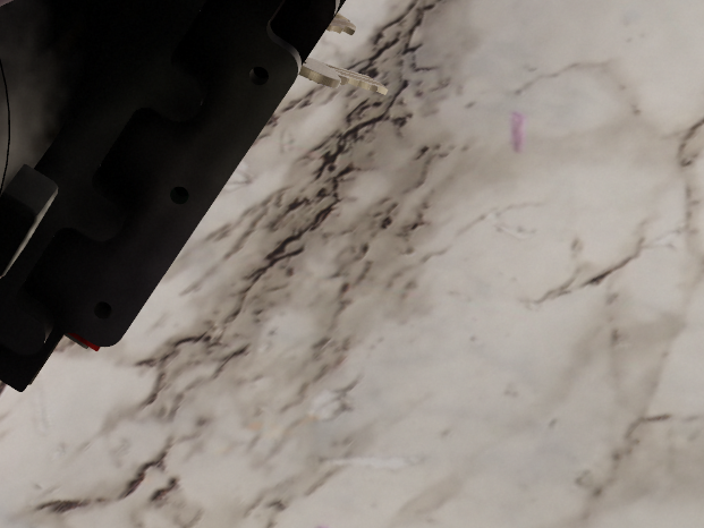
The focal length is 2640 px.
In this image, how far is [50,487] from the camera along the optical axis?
1.793 feet

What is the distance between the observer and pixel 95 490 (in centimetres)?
54.5

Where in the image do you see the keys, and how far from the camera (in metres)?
[325, 77], 0.442 metres

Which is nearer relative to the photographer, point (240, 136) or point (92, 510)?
point (240, 136)

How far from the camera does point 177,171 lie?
351 mm

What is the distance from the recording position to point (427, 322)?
0.561 m

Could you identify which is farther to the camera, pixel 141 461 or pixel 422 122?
pixel 422 122

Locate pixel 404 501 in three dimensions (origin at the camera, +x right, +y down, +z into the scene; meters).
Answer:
(0.011, 0.048, 0.534)

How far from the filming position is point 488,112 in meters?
0.596

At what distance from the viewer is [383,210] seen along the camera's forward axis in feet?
1.910

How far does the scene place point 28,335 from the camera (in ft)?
1.165

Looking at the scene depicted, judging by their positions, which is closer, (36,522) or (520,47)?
(36,522)

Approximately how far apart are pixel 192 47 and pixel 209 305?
9.04 inches

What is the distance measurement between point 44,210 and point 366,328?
0.259 meters

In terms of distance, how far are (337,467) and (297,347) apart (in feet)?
0.108

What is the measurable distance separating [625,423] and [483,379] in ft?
0.104

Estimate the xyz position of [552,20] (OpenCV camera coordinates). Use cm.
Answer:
(4.7, -5.6, 61.2)

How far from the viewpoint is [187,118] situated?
1.125 ft
